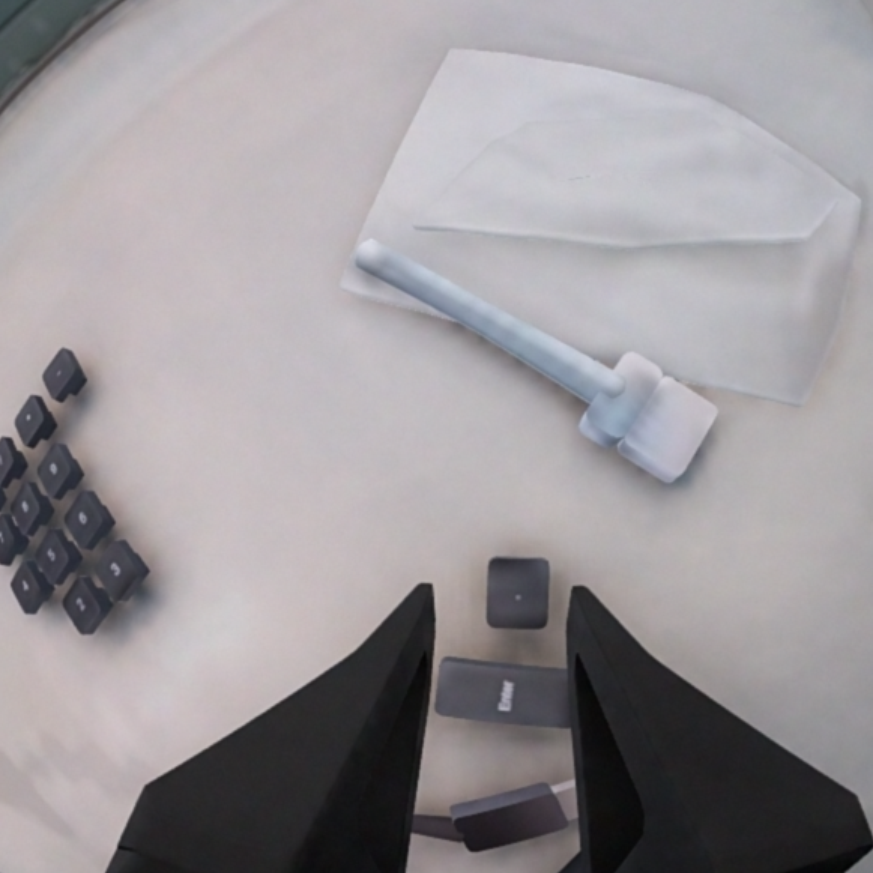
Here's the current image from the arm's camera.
Should the TCP slide left or right to align with the small cleaning brush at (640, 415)?
A) right B) left
Answer:
A) right
Along the gripper's forward direction, how far do the fingertips have left to the small cleaning brush?
A) 86 mm B) 23 mm C) 12 mm D) 45 mm
Answer:
D) 45 mm
Give me the side offset to the loose square keycap at (520, 577), measured from the fingertips.
Answer:
Right 5 mm.
In the gripper's own coordinates, how far up or down is the small cleaning brush from its approach axis?
A) up 27 mm B) down 27 mm
Answer:
A) up 27 mm
How far is the spot at (26, 511) displaced sideways from the gripper fingers?
A) left 170 mm B) right 170 mm
Answer:
A) left 170 mm
